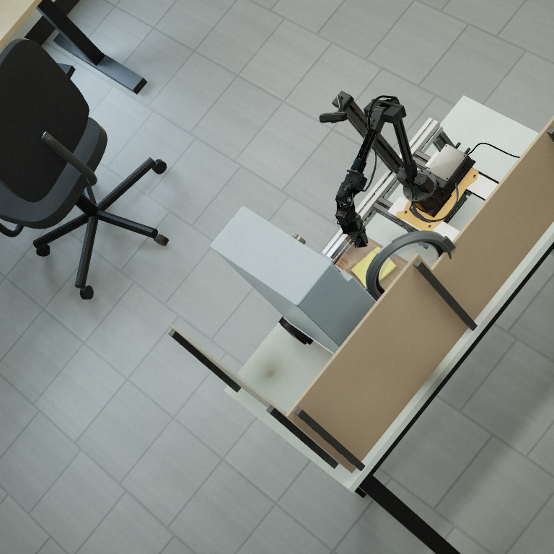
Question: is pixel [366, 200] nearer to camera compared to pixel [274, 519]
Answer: yes

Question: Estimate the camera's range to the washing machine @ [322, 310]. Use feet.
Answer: 14.1 feet from the camera.

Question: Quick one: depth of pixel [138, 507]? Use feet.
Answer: Roughly 19.5 feet.

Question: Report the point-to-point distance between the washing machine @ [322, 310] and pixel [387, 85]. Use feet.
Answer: About 7.3 feet apart.

